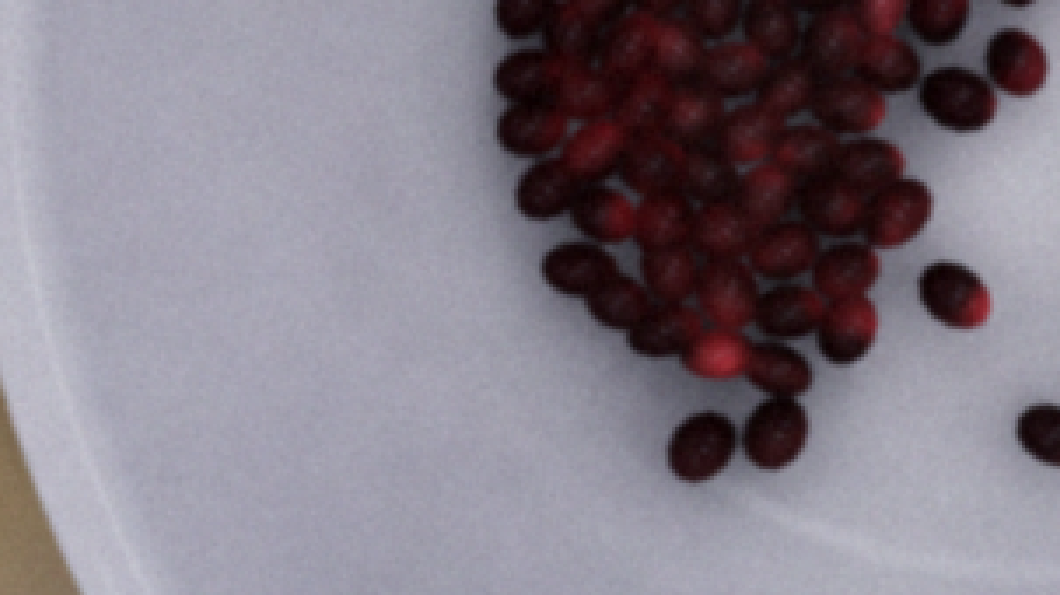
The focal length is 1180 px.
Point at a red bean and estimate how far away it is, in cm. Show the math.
Location: (767, 449)
Edges: (707, 203), (867, 349)
Size in the image = √((867 − 707)² + (349 − 203)²) = 217 px
Real size ≈ 1.9 cm
Distance = focal length × real size / size in the image = 1180 × 1.9 / 217 = 10.3 cm
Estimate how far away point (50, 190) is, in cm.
7.9
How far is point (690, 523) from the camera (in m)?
0.111
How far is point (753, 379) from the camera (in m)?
0.110
